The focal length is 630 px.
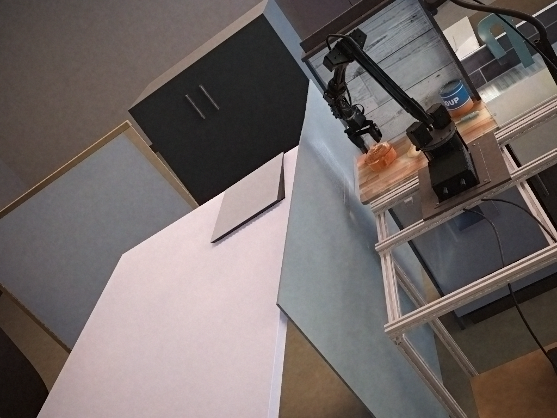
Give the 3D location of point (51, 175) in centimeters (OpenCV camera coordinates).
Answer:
(-88.7, -13.1, 245.6)

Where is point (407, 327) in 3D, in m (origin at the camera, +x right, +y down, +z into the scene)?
(0.226, 0.208, 1.104)

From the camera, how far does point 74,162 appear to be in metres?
2.421

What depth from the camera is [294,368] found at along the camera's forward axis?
7.365 feet

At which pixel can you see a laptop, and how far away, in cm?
[257, 198], 164.7 cm

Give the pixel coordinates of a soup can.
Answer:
(462, 103)

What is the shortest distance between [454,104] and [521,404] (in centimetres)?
78.7

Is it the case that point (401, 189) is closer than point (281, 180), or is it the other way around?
point (401, 189)

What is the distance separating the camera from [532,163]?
1.236 meters

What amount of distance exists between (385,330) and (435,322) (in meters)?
0.347

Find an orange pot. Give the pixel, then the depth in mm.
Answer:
(385,159), 1735 mm

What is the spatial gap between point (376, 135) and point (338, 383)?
2.731 ft

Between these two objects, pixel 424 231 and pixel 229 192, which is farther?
pixel 229 192

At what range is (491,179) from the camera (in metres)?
1.258

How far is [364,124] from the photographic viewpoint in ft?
5.636

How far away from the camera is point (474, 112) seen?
1657 mm

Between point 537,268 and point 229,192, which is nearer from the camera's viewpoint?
point 537,268

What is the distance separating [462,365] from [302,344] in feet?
3.086

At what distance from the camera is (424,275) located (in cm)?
220.3

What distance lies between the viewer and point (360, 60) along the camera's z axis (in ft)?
4.538
